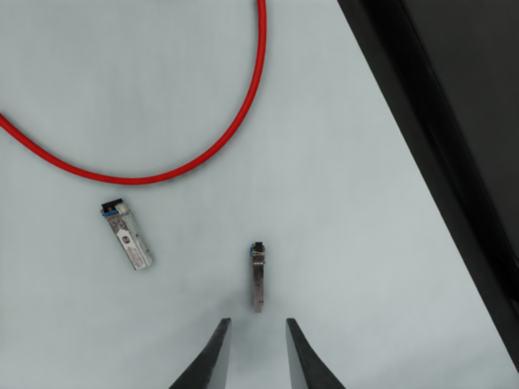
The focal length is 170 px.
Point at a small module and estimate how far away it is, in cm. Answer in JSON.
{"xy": [259, 279], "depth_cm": 14.2}
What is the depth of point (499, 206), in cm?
14.1
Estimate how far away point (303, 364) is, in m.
0.078
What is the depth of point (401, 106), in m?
0.144
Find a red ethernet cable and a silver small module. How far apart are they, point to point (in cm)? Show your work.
Red ethernet cable: at (192, 163), depth ≈ 13.0 cm
Silver small module: at (123, 217), depth ≈ 13.5 cm
Offset across the image ≈ 6.9 cm
Depth offset = 13.5 − 13.0 = 0.5 cm
Straight-line distance = √(offset across the image² + depth offset²) = √(6.9² + 0.5²) = 6.9 cm
